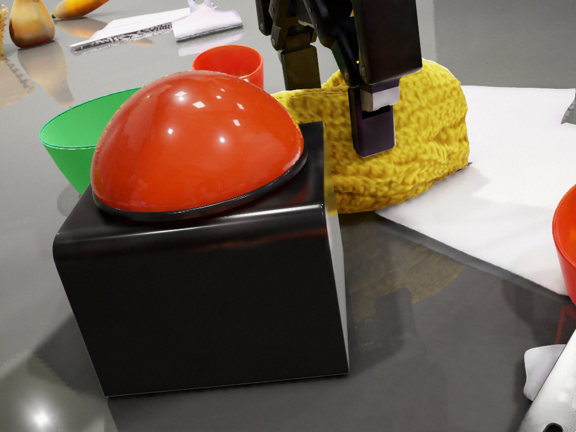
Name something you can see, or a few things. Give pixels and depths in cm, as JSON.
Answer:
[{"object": "clip", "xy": [203, 19], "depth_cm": 89.0}, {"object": "tan gourd", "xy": [34, 16], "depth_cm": 99.7}, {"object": "push button box", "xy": [197, 274], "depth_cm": 25.7}, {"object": "folded white napkin", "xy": [117, 30], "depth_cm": 99.1}]

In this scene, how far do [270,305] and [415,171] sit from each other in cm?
14.8

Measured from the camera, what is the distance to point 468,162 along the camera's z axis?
0.429 meters

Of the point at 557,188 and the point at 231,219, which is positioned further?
the point at 557,188

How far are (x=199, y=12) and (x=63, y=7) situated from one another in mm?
388

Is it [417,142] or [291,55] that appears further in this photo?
[291,55]

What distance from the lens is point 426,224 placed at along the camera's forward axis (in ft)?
1.200

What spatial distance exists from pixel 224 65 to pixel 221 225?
40.4 centimetres

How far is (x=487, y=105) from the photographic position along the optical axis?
504 millimetres

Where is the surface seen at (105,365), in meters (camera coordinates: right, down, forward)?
(-0.074, 0.061, 0.281)

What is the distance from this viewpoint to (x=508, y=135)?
0.451 m

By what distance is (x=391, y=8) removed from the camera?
302 mm

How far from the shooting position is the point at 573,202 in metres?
0.296

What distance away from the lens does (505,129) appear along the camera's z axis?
46.1cm

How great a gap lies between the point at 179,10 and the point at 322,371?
0.896 m

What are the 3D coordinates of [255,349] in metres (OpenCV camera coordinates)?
(-0.013, 0.053, 0.273)

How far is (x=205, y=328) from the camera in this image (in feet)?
0.883

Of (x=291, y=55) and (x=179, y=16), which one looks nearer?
(x=291, y=55)
